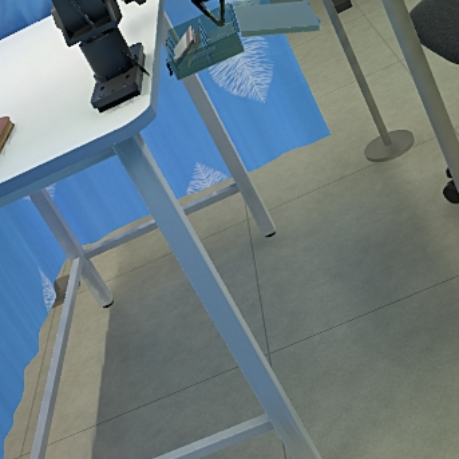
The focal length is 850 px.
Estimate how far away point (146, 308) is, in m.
2.18
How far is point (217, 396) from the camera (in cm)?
174.9
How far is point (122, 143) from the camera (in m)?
1.15
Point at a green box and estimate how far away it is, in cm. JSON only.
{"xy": [205, 56], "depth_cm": 143.8}
